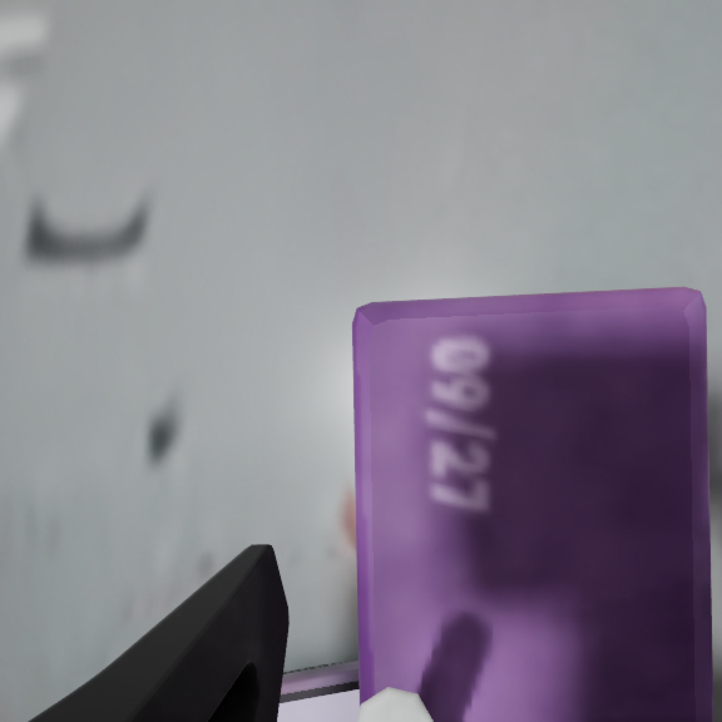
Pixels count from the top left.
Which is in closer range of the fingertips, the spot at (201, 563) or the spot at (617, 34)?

spot at (201, 563)

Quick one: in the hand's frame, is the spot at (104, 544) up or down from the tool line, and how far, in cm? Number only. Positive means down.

6.3

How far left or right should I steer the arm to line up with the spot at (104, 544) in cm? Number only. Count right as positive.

-9.8

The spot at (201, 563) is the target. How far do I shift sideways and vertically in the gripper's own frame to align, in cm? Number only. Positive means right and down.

[-7.4, 6.6]

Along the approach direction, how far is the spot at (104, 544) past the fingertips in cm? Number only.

7.0

